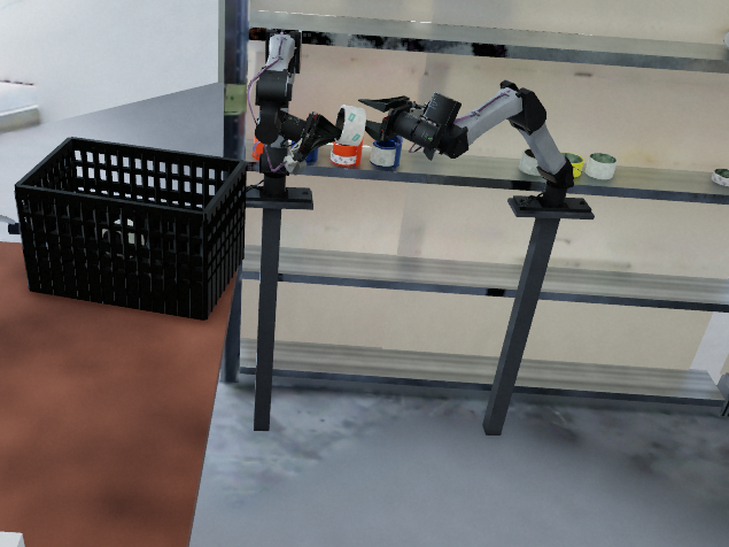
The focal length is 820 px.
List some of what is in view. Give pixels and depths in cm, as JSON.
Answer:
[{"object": "black plastic crate", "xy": [178, 251], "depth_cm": 175.0}]

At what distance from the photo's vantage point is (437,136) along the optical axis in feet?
6.438

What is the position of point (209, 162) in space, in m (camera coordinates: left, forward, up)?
(0.372, 1.950, 0.265)

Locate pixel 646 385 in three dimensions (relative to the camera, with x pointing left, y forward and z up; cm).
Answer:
(-102.4, 306.2, -41.1)

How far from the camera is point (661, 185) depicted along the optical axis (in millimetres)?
2623

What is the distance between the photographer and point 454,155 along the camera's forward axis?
6.631ft

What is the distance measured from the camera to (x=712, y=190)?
263.0 centimetres

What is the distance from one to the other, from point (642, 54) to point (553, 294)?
796mm

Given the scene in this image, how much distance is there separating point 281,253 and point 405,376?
0.633 m

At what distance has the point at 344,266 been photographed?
9.100 feet

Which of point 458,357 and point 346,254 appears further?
point 458,357

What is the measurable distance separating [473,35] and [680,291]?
3.779ft

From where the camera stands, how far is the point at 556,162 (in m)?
2.284

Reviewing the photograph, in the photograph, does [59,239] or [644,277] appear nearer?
[59,239]

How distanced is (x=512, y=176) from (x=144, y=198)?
45.31 inches

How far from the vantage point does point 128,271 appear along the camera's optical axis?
179.4 cm

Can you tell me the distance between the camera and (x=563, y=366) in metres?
3.108
